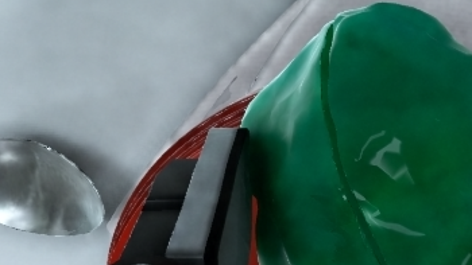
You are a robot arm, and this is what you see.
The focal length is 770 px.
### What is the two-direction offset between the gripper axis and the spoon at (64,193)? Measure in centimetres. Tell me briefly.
Needs 11.5cm to the left and 9.7cm down to point at the spoon at (64,193).

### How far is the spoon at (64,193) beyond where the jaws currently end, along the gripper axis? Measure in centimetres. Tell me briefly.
The spoon at (64,193) is 14.4cm ahead.

